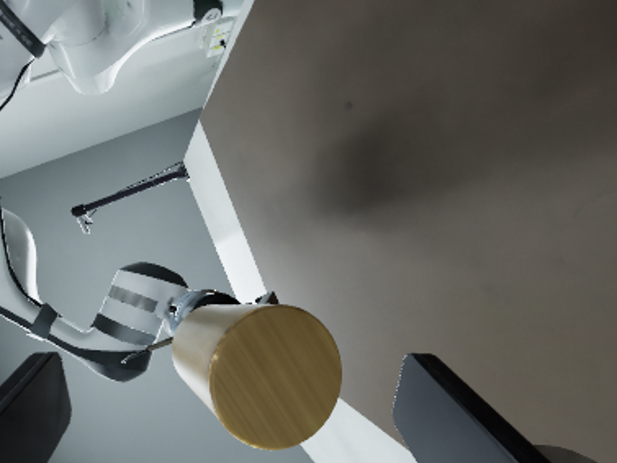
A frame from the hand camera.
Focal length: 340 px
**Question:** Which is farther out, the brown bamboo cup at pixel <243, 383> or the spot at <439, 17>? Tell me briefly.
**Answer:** Farther: the spot at <439, 17>

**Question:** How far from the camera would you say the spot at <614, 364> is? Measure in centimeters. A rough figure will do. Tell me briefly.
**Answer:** 33 centimeters or so.

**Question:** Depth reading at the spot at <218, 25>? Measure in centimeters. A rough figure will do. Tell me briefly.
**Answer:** Depth: 161 centimeters.

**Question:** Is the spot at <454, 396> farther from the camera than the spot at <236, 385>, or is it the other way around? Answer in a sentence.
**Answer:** The spot at <236, 385> is more distant.

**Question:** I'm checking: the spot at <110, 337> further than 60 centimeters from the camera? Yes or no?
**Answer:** no

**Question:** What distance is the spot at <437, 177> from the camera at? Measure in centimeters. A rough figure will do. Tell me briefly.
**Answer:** 40 centimeters or so.

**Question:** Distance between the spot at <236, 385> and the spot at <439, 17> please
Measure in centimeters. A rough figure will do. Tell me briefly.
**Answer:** Around 34 centimeters, point to point.

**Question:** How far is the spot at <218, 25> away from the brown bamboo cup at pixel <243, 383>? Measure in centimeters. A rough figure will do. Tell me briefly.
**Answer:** ~178 centimeters

